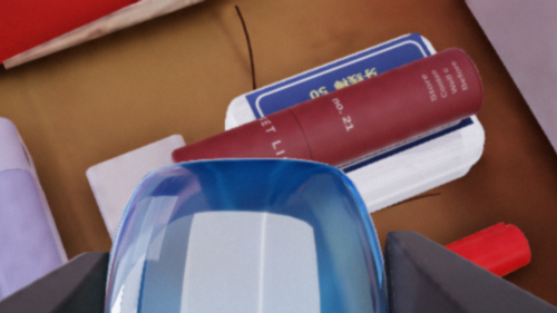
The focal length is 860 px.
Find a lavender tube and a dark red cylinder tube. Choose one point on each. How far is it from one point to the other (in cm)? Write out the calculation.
Lavender tube: at (25, 215), depth ~ 25.1 cm
Dark red cylinder tube: at (365, 126), depth ~ 25.4 cm
Offset across the image ~ 10.3 cm
Depth offset = 25.4 - 25.1 = 0.3 cm
Total distance = sqrt(offset across the image**2 + depth offset**2) = sqrt(10.3**2 + 0.3**2) = 10.3 cm
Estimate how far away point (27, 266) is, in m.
0.244
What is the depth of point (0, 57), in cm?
29.5
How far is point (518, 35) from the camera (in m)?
0.288
